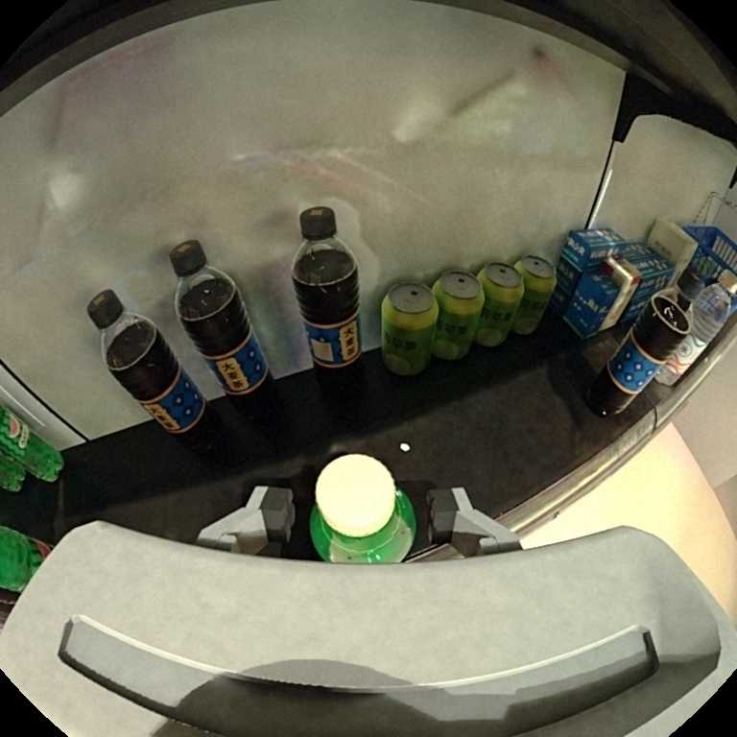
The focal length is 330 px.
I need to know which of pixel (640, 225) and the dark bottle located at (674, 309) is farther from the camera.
Pixel (640, 225).
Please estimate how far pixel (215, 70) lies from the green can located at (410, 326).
311 millimetres.
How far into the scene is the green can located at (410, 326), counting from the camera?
354 millimetres.
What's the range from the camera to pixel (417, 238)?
347 millimetres.
